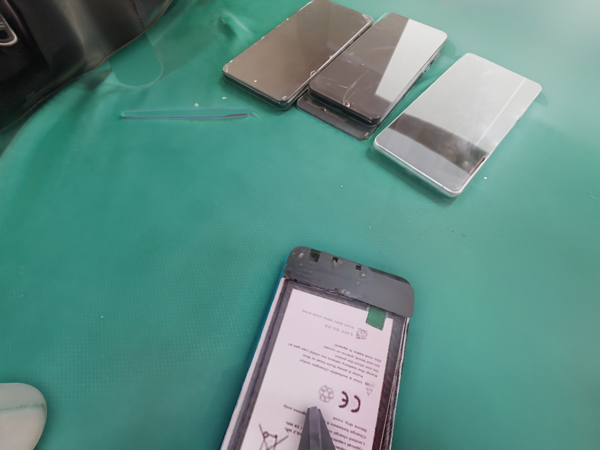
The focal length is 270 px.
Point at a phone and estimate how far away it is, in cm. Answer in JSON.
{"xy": [306, 55], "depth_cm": 26.1}
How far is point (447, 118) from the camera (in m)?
0.226
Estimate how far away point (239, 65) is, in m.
0.253
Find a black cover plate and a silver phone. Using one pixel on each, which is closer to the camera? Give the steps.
Black cover plate: at (354, 279), depth ≈ 15.3 cm
Silver phone: at (478, 98), depth ≈ 23.7 cm
Compare the depths: 15.3 < 23.7
Closer: black cover plate
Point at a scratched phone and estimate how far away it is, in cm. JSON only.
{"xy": [372, 68], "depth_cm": 25.3}
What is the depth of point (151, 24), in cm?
29.2
